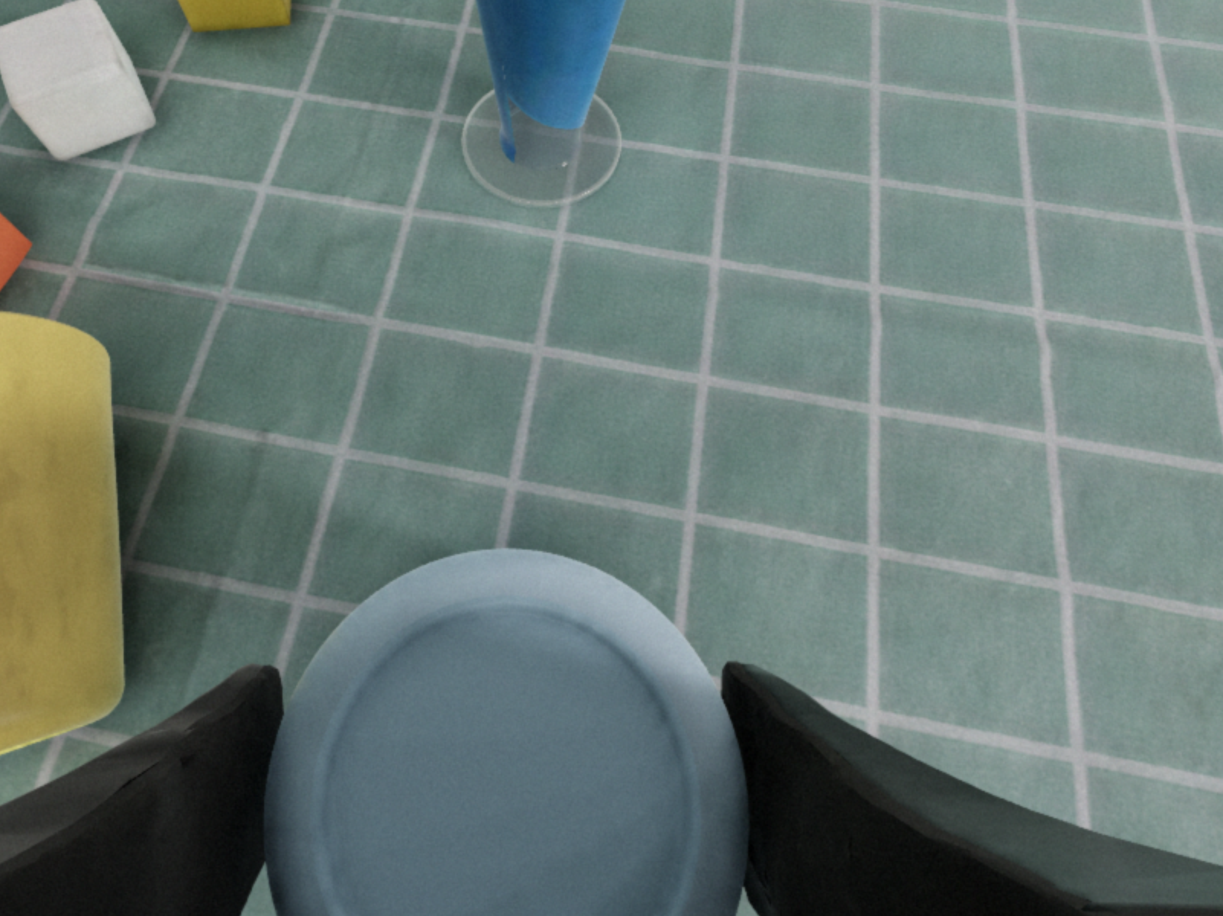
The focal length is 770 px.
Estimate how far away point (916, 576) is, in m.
0.196
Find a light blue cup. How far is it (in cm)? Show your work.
Pixel: (519, 878)
Opposite edges: (264, 802), (748, 802)
Size in the image = 748 − 264 = 484 px
Actual size ≈ 5.5 cm
Depth = focal length × actual size / size in the image = 770 × 5.5 / 484 = 8.8 cm
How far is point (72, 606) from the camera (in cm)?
15.4
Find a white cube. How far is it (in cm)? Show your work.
Pixel: (80, 93)
Opposite edges: (10, 102), (129, 56)
Size in the image = √((129 − 10)² + (102 − 56)²) = 128 px
Actual size ≈ 4.0 cm
Depth = focal length × actual size / size in the image = 770 × 4.0 / 128 = 24.1 cm
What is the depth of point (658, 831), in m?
0.086
